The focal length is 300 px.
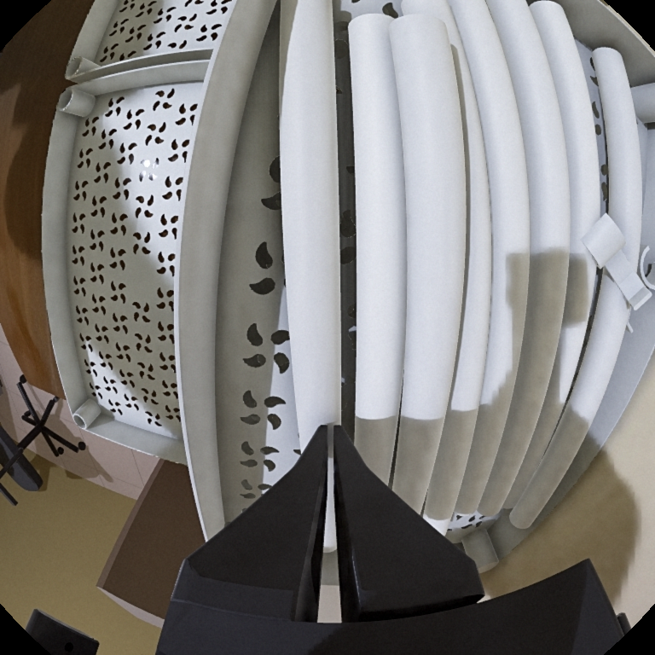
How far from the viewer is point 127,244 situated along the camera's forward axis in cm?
19.4

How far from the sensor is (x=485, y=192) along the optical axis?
7.4 centimetres

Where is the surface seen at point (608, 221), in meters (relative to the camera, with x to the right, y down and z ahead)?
(0.103, -0.039, 0.068)

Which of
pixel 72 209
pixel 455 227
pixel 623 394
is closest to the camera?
pixel 455 227

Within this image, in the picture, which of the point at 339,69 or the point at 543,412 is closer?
the point at 339,69

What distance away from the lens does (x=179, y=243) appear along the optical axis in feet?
0.211

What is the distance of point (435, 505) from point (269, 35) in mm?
218

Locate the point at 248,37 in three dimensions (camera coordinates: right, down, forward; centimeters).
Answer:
(-2.4, -8.7, 5.6)

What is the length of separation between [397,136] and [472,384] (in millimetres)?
86

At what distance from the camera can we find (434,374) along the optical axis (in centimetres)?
8.7

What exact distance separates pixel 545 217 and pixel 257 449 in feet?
0.496

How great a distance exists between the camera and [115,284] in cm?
20.6

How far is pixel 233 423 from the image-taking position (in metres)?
0.121

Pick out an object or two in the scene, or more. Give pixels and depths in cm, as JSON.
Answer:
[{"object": "white hook", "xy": [602, 233], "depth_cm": 7.1}, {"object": "white tray", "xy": [149, 79], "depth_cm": 13.6}, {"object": "white rod", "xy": [434, 220], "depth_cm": 6.9}]

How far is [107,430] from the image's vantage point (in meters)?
0.242

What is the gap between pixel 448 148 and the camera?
0.060 meters

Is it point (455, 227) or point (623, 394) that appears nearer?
point (455, 227)
